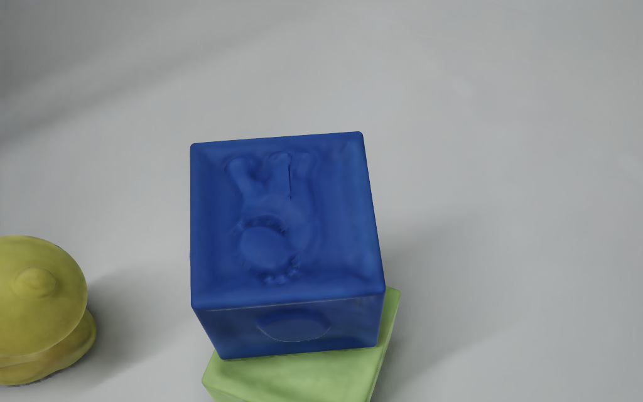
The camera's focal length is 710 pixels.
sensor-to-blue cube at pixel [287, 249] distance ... 19.9 cm
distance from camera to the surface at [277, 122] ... 34.9 cm
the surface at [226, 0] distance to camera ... 38.7 cm
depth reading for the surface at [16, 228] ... 32.4 cm
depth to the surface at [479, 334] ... 29.7 cm
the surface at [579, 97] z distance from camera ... 35.3 cm
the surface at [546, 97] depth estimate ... 35.3 cm
